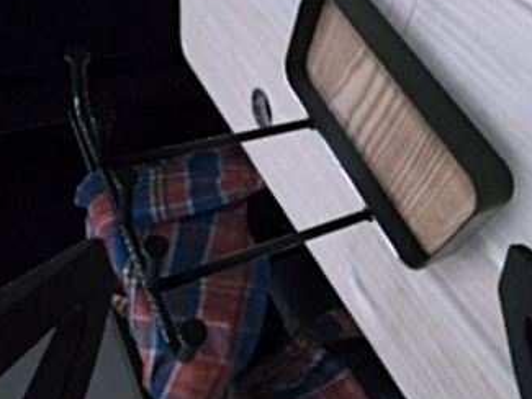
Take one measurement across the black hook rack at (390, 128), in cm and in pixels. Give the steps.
True span ≈ 20.6 cm
Opposite edges: (113, 212), (438, 82)
Span in pixels = √((438 - 113)² + (212 - 82)²) = 350 px
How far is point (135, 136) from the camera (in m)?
1.785
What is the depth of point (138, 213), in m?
1.179
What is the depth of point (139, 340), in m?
1.017
